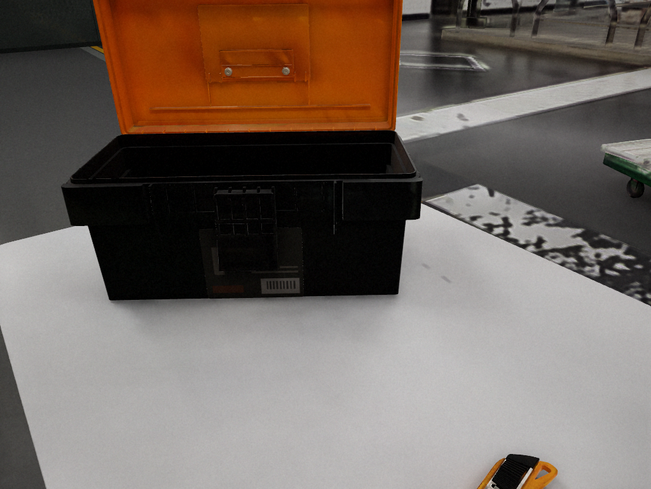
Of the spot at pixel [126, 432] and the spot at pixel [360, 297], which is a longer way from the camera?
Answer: spot at pixel [360, 297]
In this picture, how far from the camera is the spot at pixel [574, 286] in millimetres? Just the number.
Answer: 623
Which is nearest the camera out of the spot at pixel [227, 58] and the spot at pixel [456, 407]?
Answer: spot at pixel [456, 407]
